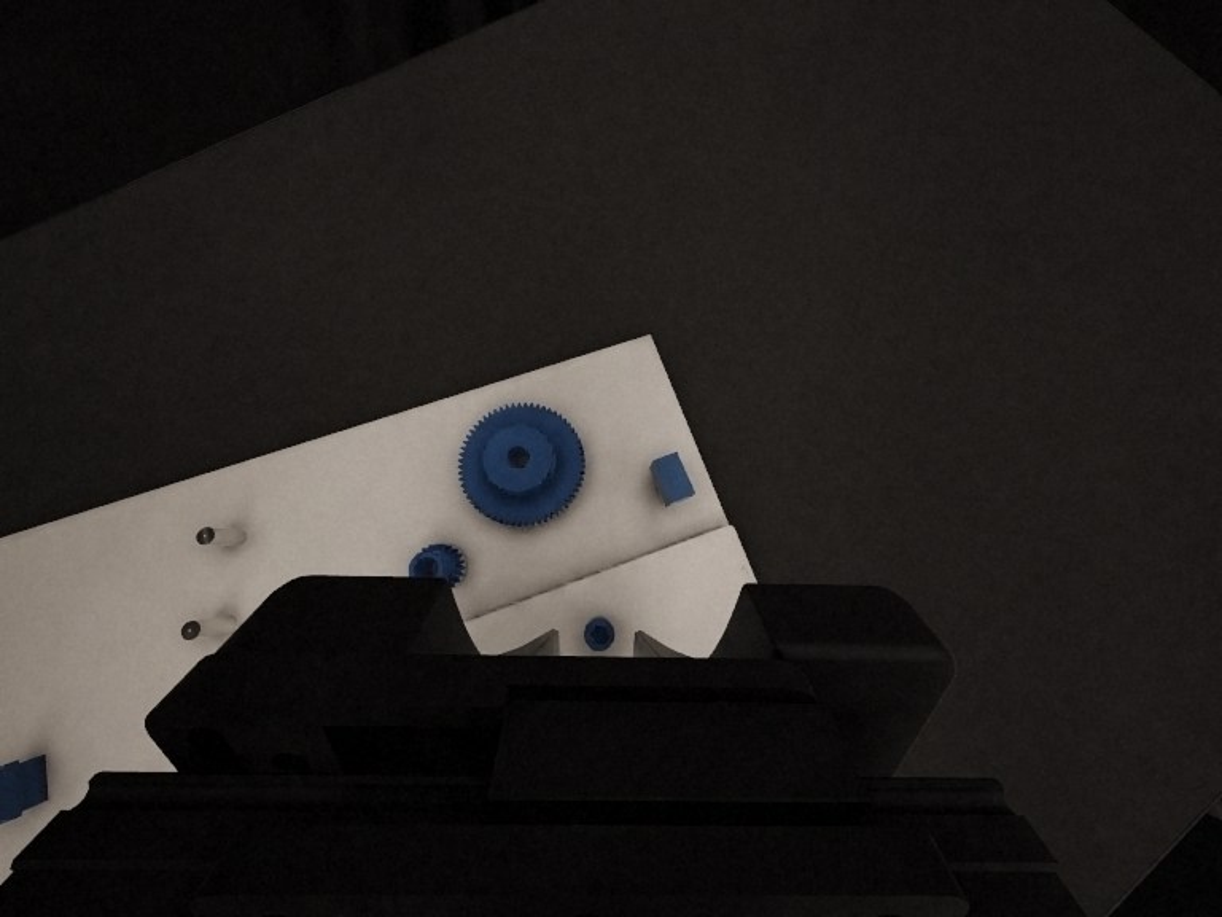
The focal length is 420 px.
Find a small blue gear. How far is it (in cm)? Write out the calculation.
Pixel: (449, 554)
Edge pixels: (415, 556), (464, 569)
Apparent size = √((464 − 415)² + (569 − 556)²) = 51 px
Actual size ≈ 2.3 cm
Depth = focal length × actual size / apparent size = 420 × 2.3 / 51 = 18.9 cm
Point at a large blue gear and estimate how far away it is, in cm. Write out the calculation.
Pixel: (495, 472)
Edge pixels: (458, 464), (585, 464)
Apparent size = 585 − 458 = 127 px
Actual size ≈ 6.2 cm
Depth = focal length × actual size / apparent size = 420 × 6.2 / 127 = 20.5 cm
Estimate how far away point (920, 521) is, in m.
0.223
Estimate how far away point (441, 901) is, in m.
0.026
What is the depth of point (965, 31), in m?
0.305
